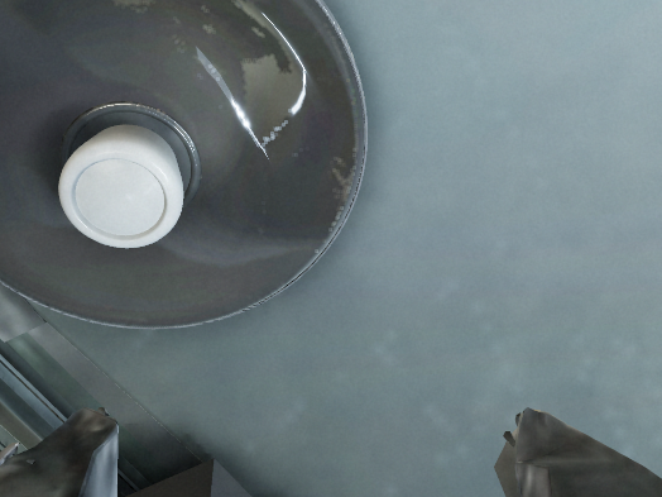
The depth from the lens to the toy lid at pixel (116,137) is 16.8 cm.
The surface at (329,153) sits 18.8 cm from the camera.
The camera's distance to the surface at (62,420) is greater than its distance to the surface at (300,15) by 7.6 cm.
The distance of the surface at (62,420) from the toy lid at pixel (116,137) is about 11.8 cm.
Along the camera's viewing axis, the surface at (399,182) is 21.1 cm out.
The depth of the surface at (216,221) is 19.5 cm.
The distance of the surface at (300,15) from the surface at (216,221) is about 5.4 cm.
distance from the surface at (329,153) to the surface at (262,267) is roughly 3.7 cm
